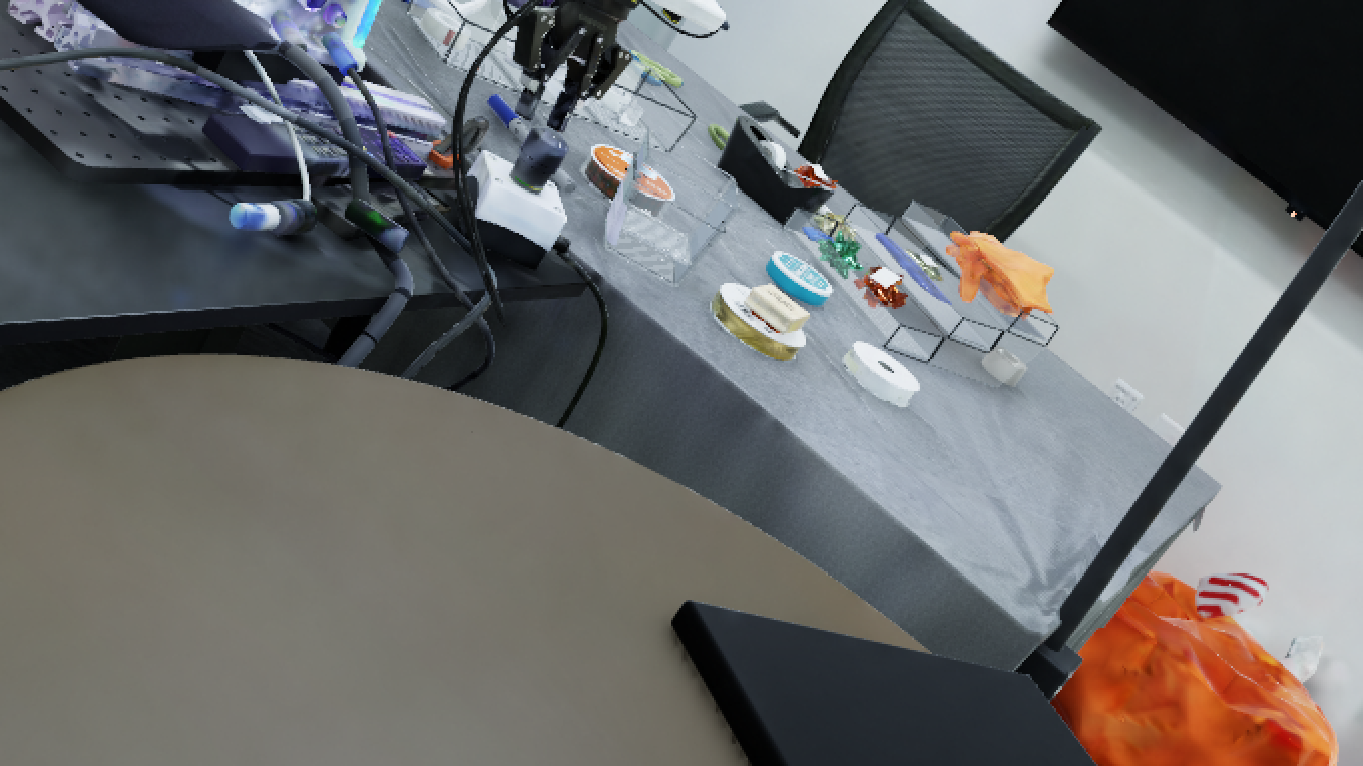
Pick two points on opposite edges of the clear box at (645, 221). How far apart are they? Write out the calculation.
Real size ≈ 10.5 cm
Opposite edges: (615, 196), (696, 264)
Apparent size = sqrt((696 - 615)^2 + (264 - 196)^2) = 106 px
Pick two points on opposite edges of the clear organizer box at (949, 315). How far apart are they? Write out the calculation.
Real size ≈ 28.4 cm
Opposite edges: (848, 213), (1010, 376)
Apparent size = sqrt((1010 - 848)^2 + (376 - 213)^2) = 230 px
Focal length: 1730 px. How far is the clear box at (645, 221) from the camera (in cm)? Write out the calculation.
Distance from the camera = focal length * real size / apparent size = 1730 * 10.5 / 106 = 171.4 cm
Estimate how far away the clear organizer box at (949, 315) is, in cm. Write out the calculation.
Distance from the camera = focal length * real size / apparent size = 1730 * 28.4 / 230 = 213.6 cm
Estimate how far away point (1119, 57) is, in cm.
332.9
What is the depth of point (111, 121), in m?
1.22
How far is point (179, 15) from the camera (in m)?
1.23
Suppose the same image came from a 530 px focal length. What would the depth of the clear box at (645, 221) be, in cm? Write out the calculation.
Distance from the camera = focal length * real size / apparent size = 530 * 10.5 / 106 = 52.5 cm
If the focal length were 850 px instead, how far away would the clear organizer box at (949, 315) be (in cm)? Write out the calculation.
Distance from the camera = focal length * real size / apparent size = 850 * 28.4 / 230 = 105.0 cm
